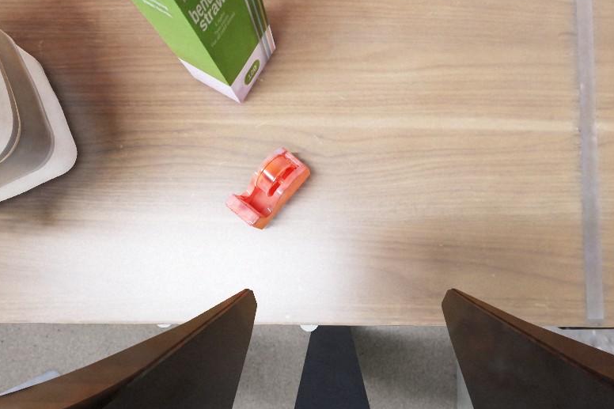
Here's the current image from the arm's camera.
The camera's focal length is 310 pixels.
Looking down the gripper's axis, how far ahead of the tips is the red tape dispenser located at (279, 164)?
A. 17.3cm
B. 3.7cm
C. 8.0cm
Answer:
A
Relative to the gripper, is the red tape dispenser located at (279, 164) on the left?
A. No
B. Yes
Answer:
B
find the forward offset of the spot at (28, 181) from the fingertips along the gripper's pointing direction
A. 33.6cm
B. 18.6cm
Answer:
B
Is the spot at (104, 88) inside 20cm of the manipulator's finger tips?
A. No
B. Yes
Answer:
A
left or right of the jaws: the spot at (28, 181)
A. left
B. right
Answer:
A
